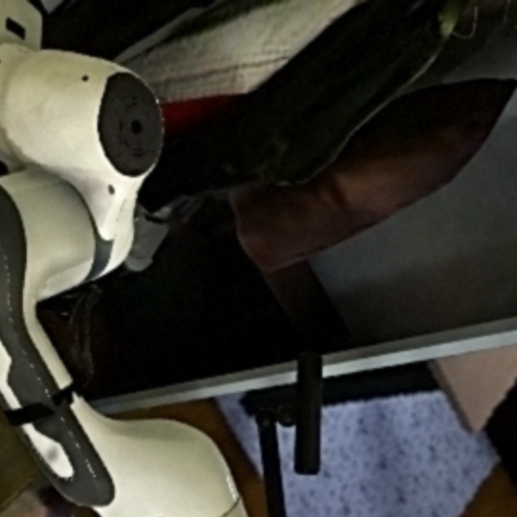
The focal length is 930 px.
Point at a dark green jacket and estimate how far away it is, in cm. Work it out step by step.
Pixel: (388, 67)
Edges: (345, 66), (385, 106)
Apparent span = √((385 − 345)² + (106 − 66)²) = 57 px
Actual span ≈ 9.3 cm
Distance from the camera = focal length × actual span ÷ apparent span = 930 × 9.3 ÷ 57 = 151.7 cm
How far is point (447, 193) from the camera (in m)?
2.185
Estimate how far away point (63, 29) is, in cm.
183.5
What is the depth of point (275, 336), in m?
2.546
